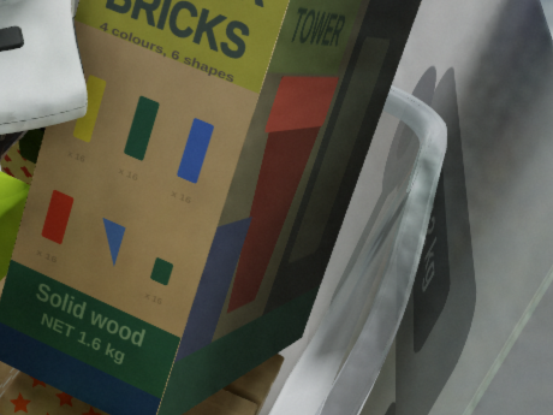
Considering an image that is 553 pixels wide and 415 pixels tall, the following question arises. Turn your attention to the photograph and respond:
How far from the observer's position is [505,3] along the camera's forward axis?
0.68 metres

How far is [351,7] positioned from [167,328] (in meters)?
0.19

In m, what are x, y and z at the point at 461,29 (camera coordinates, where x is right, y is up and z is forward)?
(0.130, 0.125, 0.783)

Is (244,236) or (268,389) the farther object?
(268,389)

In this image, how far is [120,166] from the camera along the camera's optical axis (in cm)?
52.6

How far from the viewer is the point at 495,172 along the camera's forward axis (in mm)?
558

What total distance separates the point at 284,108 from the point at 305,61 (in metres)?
0.03

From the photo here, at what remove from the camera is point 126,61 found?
1.702 feet

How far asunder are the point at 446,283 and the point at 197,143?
6.10 inches

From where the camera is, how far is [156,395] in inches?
20.97

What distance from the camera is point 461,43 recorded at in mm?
765

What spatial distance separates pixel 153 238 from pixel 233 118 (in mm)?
70

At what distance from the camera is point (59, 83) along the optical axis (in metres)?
0.47

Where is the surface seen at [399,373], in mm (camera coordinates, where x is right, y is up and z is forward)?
(67, -91, 599)

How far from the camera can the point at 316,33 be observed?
21.07 inches

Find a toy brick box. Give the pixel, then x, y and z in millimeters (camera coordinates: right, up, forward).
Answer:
[225, 96], at (-23, 49, 503)
